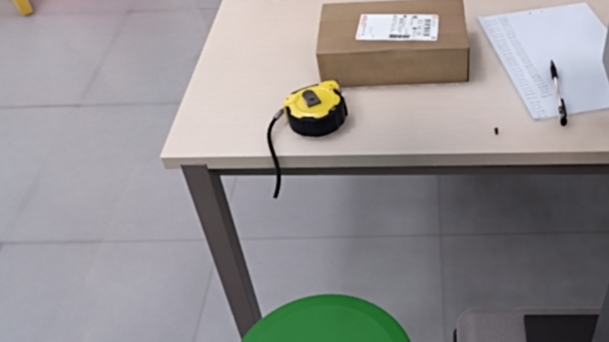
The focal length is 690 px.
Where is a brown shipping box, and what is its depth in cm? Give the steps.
Position in the image: (355, 40)
Edge pixels: (316, 46), (467, 39)
Span in pixels = sqrt((467 - 316)**2 + (46 - 39)**2) = 151 px
Actual span ~ 24.0 cm
Depth = focal length * actual span / span in pixels = 690 * 24.0 / 151 = 109.7 cm
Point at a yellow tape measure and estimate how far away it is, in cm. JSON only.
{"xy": [316, 113], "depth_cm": 101.8}
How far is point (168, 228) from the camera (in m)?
1.91
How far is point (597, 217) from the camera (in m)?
1.88
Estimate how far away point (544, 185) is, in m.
1.97
